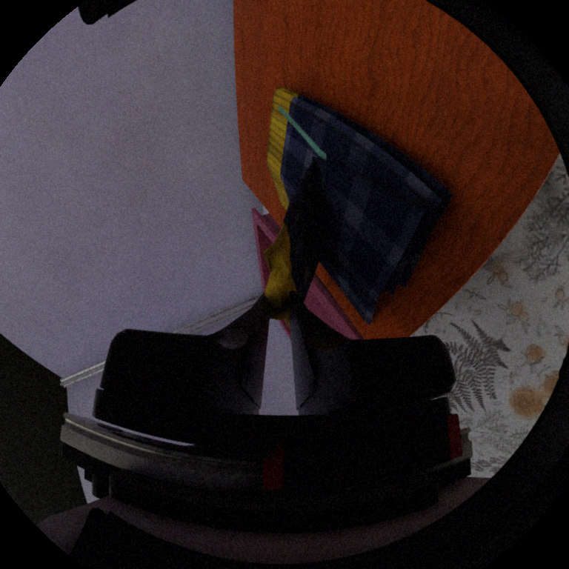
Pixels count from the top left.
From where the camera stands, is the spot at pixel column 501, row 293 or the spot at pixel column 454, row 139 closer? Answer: The spot at pixel column 454, row 139.
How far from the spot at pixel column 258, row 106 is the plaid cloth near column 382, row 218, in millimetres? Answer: 226 millimetres.
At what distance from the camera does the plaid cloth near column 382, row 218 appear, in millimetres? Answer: 113 millimetres.
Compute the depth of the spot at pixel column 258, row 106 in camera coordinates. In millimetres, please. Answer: 227 millimetres.
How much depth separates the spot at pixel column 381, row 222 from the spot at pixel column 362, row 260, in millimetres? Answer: 28 millimetres.
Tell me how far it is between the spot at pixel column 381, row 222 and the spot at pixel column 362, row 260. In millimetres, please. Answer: 33 millimetres.
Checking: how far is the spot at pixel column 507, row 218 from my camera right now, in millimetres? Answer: 70 millimetres.
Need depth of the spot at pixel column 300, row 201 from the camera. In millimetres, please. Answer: 139 millimetres.
